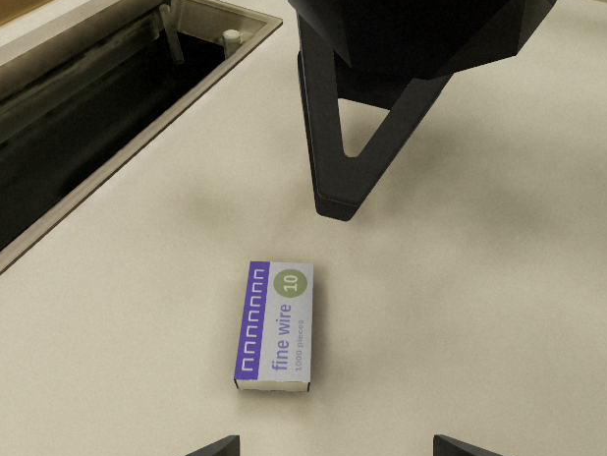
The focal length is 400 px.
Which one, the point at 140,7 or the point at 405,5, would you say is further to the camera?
the point at 140,7

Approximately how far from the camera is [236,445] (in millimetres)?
105

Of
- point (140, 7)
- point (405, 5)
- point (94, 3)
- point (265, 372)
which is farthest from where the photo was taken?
point (140, 7)

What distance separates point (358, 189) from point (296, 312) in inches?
2.44

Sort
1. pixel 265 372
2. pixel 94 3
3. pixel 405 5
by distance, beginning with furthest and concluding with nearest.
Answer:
pixel 94 3, pixel 265 372, pixel 405 5

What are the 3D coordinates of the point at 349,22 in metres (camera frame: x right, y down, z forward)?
(0.002, -0.010, 0.019)

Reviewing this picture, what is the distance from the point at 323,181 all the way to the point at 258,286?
62mm

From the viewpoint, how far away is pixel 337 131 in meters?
0.130

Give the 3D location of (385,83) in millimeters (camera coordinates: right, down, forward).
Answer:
(37, -66, 177)

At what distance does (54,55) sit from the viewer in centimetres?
26.0

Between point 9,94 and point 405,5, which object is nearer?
point 405,5

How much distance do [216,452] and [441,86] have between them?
119 mm

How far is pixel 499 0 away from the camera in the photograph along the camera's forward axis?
16mm

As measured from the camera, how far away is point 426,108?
12.8 cm

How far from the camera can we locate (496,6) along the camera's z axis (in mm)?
16

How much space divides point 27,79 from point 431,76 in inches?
12.96

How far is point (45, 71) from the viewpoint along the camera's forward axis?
286 mm

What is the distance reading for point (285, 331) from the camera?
0.160m

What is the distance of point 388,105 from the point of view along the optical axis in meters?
0.181

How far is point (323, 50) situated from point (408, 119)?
1.40 inches

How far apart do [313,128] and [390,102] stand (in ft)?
0.211

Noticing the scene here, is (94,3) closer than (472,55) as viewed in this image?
No

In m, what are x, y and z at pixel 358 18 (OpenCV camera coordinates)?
(0.003, -0.010, 0.018)
